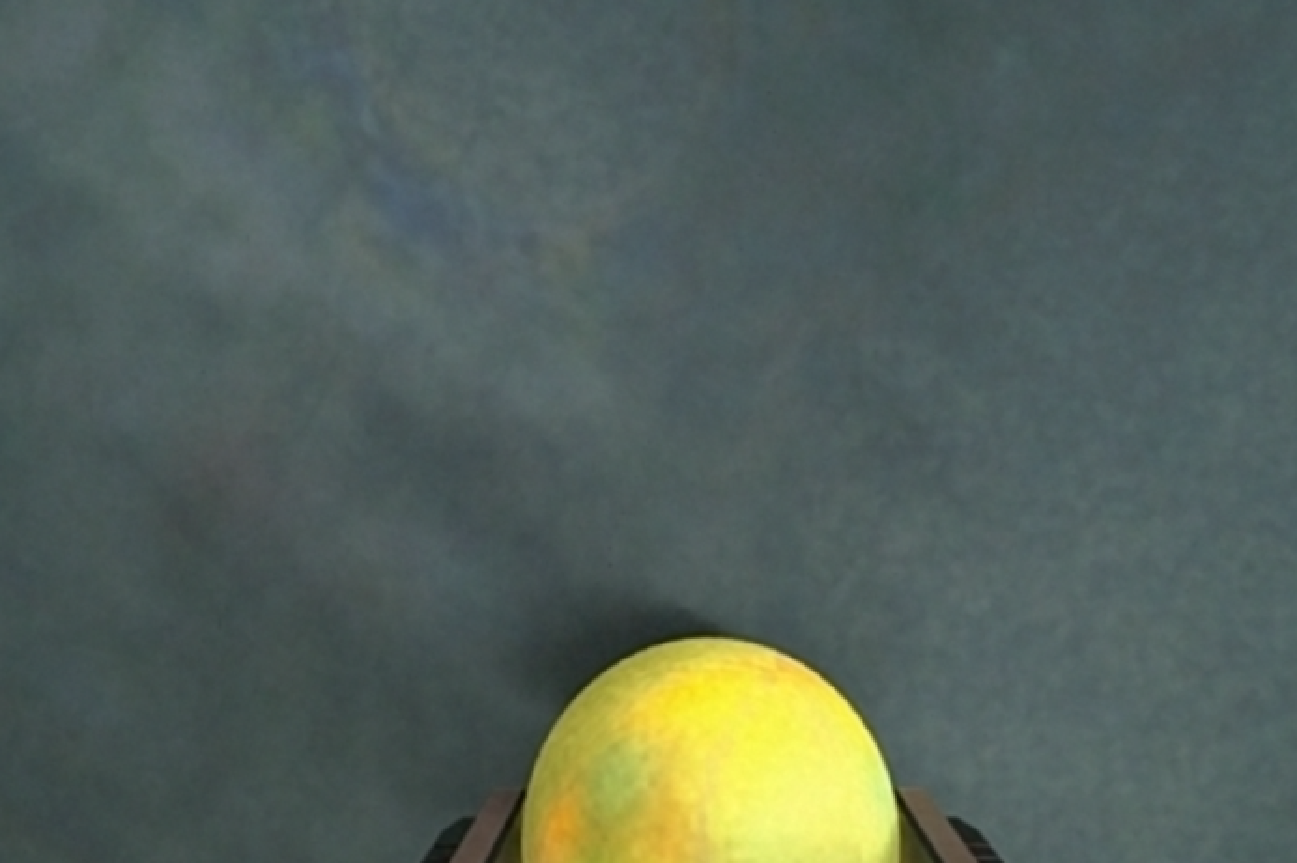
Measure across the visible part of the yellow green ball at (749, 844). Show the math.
Real span ≈ 5.9 cm
Edge pixels: (521, 844), (898, 844)
Span in pixels = 898 - 521 = 377 px
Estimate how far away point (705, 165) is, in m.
0.17
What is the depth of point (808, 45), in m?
0.17
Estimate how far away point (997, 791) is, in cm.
17.8
